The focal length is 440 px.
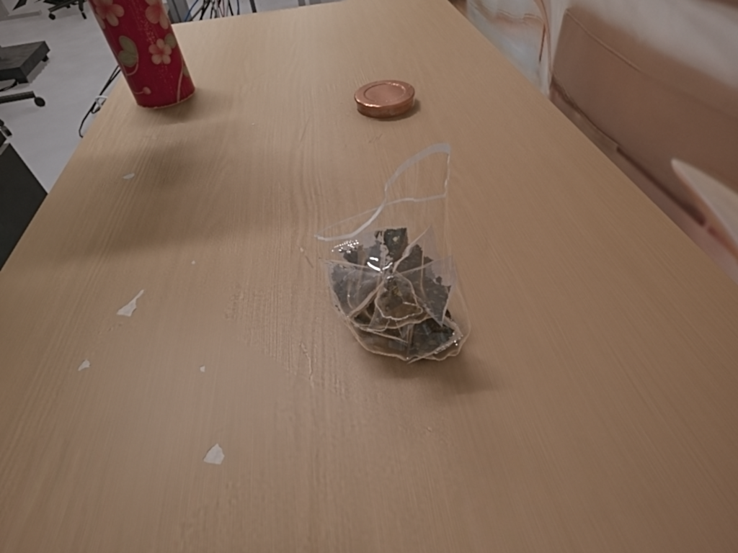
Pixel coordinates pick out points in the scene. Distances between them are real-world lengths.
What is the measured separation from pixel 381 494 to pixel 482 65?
0.696 m

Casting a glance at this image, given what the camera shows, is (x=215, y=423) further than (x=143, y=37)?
No

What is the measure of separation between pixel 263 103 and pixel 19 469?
0.582 metres

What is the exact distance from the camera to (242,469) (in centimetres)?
30.3

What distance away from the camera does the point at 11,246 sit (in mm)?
671

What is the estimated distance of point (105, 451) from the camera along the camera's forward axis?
32.1 cm

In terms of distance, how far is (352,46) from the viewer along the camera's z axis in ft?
2.799

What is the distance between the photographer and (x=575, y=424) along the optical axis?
305mm

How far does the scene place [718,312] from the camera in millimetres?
358

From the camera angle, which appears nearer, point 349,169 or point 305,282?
point 305,282

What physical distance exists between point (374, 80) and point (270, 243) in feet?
1.356

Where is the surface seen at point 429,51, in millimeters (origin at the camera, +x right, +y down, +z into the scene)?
(110, -413, 800)

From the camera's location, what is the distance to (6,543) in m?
0.284

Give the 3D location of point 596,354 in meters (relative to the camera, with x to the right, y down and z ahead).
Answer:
(0.178, 0.061, 0.341)

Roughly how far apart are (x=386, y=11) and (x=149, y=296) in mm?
869

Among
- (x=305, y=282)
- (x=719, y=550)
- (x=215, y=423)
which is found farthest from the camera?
(x=305, y=282)

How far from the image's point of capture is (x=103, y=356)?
0.382 meters
